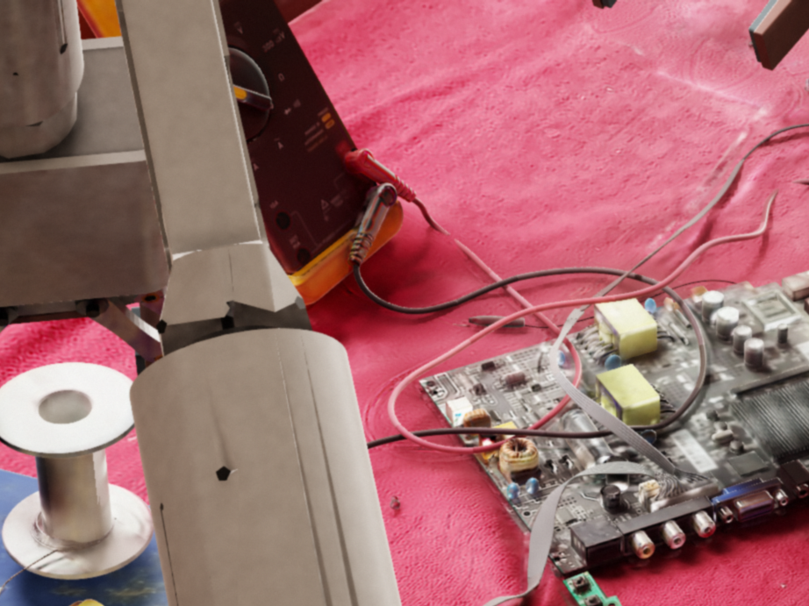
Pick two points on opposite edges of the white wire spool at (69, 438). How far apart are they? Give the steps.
Real size: about 7.5 cm
Edge pixels: (67, 362), (75, 579)
Size in the image = sqrt((75 - 67)^2 + (579 - 362)^2) = 217 px
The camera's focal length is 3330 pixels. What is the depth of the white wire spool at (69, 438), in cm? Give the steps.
Distance from the camera = focal length * real size / size in the image = 3330 * 7.5 / 217 = 115.1 cm
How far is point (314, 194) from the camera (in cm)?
150.9
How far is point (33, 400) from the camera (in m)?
1.134
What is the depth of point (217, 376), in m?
0.769
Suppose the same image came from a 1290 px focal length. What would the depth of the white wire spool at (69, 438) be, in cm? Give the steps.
Distance from the camera = focal length * real size / size in the image = 1290 * 7.5 / 217 = 44.6 cm
